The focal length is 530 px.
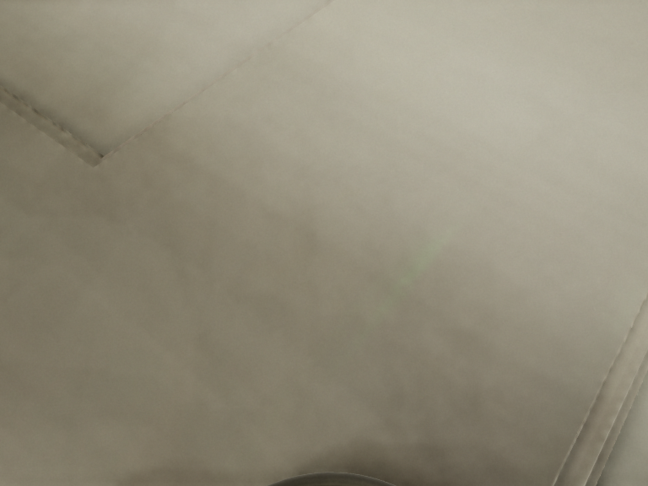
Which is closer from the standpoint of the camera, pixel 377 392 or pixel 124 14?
pixel 377 392

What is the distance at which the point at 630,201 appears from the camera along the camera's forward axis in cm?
18.5

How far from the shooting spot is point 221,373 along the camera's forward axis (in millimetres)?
149

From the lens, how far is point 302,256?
172 millimetres

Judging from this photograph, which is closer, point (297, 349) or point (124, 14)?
point (297, 349)

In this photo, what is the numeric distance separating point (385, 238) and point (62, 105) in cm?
16.6

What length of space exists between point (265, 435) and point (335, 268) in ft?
0.181

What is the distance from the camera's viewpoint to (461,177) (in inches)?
7.56

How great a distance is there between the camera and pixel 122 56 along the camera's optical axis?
0.265m

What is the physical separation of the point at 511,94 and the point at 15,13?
0.260 m

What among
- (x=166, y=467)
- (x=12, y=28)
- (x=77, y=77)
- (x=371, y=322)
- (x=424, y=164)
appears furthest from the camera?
(x=12, y=28)

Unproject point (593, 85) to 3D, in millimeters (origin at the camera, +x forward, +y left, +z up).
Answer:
(223, -113, 66)

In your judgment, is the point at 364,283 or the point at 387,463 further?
the point at 364,283

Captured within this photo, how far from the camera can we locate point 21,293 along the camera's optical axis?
164mm

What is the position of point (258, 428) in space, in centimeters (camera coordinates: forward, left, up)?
(14.0, 1.7, -4.8)

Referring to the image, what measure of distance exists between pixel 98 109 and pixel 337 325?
0.160m

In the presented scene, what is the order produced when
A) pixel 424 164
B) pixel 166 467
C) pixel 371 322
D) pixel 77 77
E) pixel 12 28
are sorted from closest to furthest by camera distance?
pixel 166 467 → pixel 371 322 → pixel 424 164 → pixel 77 77 → pixel 12 28

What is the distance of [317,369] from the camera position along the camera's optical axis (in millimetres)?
149

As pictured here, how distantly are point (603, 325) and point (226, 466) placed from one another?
0.114 m

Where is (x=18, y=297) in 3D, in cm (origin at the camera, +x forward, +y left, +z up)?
(16.4, 9.3, -1.7)

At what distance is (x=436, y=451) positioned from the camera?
136 mm

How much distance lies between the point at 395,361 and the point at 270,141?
0.099 metres

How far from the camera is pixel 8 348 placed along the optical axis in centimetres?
15.3
